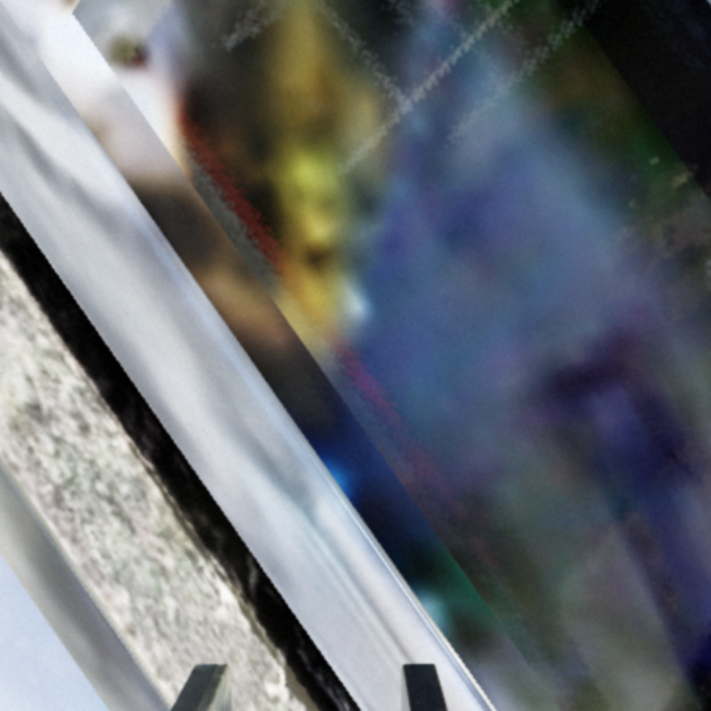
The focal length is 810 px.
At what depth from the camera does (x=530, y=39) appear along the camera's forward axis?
24.0cm

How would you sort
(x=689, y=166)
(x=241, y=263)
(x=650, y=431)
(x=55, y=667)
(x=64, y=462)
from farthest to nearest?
(x=55, y=667) > (x=64, y=462) > (x=241, y=263) > (x=650, y=431) > (x=689, y=166)

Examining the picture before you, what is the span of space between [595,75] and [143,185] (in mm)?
186

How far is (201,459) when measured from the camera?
1.192ft

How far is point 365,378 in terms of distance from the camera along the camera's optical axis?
0.31 metres

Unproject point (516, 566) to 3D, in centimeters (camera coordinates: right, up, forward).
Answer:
(6.1, -8.0, 30.7)

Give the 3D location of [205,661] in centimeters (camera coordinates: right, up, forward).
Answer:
(-6.6, -13.5, 35.6)

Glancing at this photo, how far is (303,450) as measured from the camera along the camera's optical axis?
1.100 feet

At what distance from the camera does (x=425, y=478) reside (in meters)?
0.31

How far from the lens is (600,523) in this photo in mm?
283

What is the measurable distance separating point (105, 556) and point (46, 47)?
0.22 m

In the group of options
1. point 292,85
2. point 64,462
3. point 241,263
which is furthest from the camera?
point 64,462

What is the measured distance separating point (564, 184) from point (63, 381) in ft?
0.80

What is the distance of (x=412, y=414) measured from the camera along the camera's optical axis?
1.004 feet

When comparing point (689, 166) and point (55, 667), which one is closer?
point (689, 166)

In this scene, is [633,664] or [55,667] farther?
[55,667]

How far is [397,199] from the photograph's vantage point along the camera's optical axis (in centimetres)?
27.9

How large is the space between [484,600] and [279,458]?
0.330 feet

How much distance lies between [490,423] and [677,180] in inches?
4.10

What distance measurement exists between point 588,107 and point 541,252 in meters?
0.05

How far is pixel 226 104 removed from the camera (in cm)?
29.9

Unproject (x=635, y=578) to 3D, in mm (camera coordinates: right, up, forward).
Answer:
(98, -78, 284)
